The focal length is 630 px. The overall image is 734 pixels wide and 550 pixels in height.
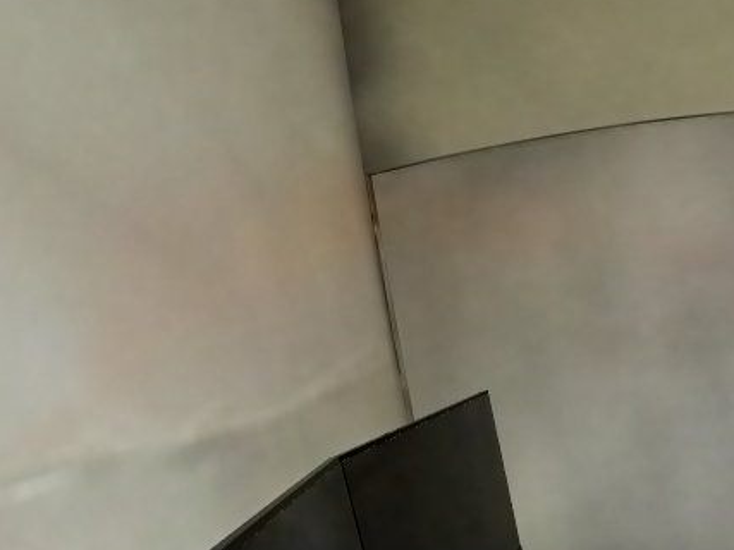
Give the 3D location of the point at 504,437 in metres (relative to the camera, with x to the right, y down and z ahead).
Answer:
(0.338, 0.398, 1.484)

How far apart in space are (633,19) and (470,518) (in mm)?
1285

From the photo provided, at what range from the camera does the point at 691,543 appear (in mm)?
1305

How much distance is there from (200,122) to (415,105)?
83.5 cm

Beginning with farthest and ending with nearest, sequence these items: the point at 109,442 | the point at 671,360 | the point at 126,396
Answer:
the point at 671,360 → the point at 126,396 → the point at 109,442

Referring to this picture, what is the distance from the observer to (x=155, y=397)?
2.177 ft

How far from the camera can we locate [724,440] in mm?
1309

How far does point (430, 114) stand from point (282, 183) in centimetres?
61.0

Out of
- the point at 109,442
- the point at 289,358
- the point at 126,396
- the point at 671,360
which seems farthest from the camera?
the point at 671,360

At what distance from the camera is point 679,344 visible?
136.9cm

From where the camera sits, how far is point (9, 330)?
49.1cm

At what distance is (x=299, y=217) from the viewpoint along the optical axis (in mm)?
1175

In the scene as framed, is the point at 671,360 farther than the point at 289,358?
Yes

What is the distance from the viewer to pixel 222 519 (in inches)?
28.14

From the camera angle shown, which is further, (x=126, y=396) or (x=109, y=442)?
(x=126, y=396)

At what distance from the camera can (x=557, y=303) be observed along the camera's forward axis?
1472mm

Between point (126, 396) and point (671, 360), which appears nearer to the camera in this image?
point (126, 396)

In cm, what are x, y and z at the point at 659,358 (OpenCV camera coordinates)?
(69.7, 18.0, 138.2)

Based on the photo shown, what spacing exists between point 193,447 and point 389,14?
134.9 centimetres

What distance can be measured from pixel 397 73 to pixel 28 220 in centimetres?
125.4

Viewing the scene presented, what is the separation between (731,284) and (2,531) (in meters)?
1.501

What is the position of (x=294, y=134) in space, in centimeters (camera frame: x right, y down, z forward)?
(-14.5, -27.9, 123.0)

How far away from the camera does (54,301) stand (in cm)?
55.2
